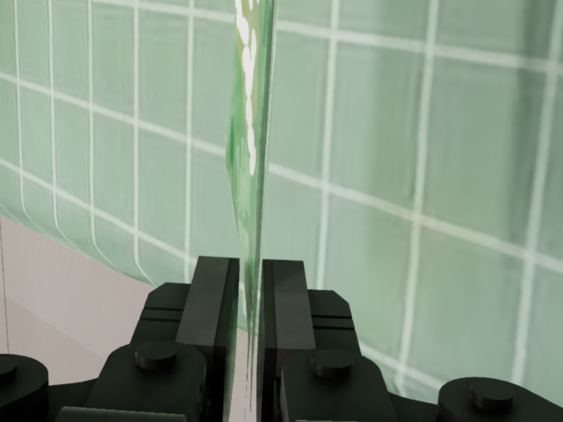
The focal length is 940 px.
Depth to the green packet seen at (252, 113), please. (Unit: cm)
14.5 cm, roughly.
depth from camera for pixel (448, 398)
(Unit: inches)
4.3 in.
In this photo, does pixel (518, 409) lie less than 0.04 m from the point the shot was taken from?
Nope
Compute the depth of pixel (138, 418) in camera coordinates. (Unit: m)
Close to 0.090 m.
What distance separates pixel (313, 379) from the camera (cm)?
About 11.1 cm from the camera.
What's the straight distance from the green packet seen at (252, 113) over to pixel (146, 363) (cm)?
It's about 4.9 cm.
